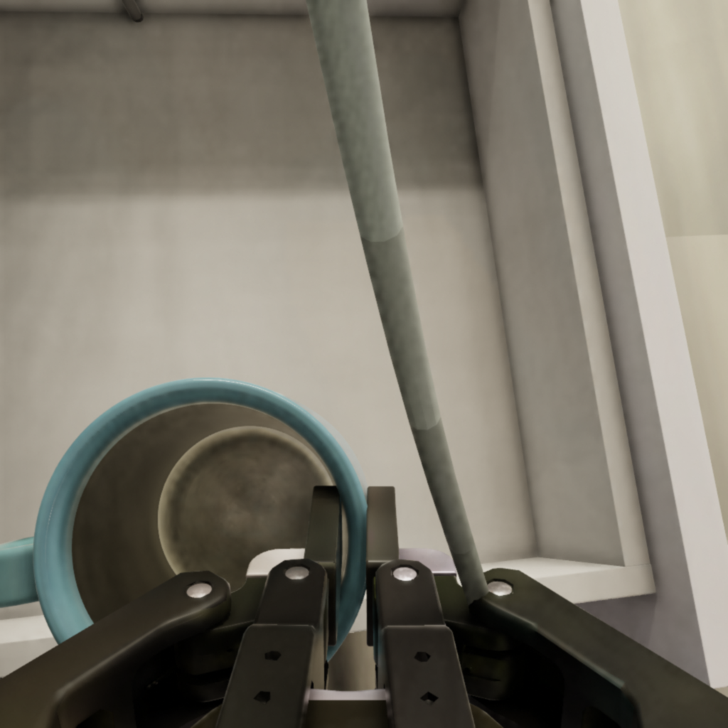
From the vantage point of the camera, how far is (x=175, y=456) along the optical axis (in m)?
0.238

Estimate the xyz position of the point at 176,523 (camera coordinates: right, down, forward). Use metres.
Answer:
(-0.066, 0.056, 0.249)

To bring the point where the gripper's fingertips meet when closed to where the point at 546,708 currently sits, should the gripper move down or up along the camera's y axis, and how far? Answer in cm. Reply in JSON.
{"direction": "down", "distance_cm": 2.4}

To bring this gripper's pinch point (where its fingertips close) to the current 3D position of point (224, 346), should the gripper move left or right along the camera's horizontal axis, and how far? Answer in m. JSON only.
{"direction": "left", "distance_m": 0.074}

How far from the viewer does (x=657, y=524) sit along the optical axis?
293 millimetres

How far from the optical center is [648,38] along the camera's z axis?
4.389 ft

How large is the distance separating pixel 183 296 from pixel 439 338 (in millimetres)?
147

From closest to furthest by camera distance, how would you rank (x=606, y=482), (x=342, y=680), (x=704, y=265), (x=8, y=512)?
(x=606, y=482) → (x=8, y=512) → (x=342, y=680) → (x=704, y=265)

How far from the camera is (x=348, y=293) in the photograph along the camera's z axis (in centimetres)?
40.7

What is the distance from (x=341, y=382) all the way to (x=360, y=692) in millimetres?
285

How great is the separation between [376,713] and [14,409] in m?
0.318

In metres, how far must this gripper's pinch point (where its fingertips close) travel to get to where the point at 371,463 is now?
0.200

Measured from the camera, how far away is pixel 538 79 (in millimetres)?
347

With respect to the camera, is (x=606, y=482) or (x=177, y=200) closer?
(x=606, y=482)

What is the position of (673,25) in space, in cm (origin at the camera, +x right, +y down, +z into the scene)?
(59.3, -64.9, 135.3)

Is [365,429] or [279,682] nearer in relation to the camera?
[279,682]

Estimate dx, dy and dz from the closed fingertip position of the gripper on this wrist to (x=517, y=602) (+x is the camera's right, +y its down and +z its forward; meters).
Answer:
(0.031, 0.002, -0.057)

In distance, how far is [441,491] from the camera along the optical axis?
0.365 feet

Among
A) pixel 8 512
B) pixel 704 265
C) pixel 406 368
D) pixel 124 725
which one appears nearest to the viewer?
pixel 406 368

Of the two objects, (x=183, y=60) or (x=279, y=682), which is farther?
(x=183, y=60)

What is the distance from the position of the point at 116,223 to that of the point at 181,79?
0.324 feet

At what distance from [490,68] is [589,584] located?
0.288 meters

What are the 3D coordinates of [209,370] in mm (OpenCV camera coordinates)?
(-84, 4, 386)

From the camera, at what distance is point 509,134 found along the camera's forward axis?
1.274ft

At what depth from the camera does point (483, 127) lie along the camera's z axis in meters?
0.427

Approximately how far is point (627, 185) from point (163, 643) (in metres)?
0.269

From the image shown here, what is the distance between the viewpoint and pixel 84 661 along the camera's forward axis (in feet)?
0.380
